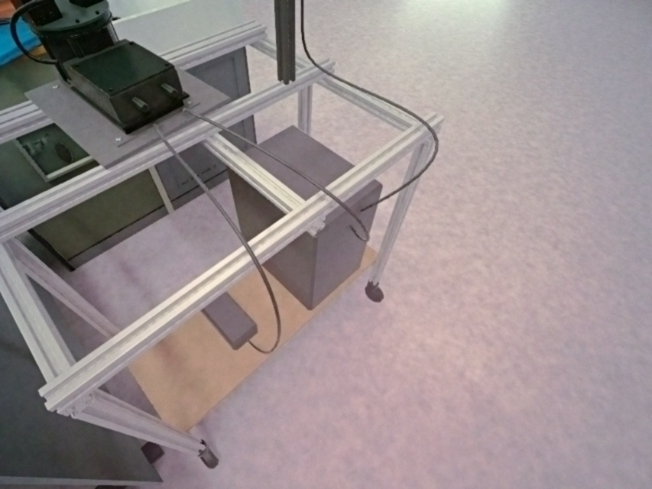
From the lens, the point at <139, 215> is about ninety-five centimetres away.
Looking through the camera, the point at <342, 254> is about sixty-two centimetres away.
Of the point at <291, 311> and the point at <180, 117>, the shallower in depth is the point at <180, 117>.
The point at <180, 117> and the point at <139, 215> sit about sixty-three centimetres from each other.
